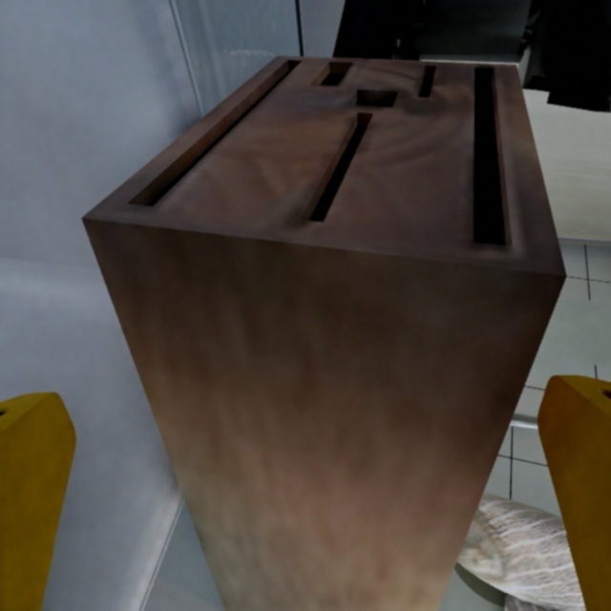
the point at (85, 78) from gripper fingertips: 0.083 m
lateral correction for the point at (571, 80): Right
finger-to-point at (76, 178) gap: 0.087 m
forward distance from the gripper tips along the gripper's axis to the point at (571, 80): 0.187 m
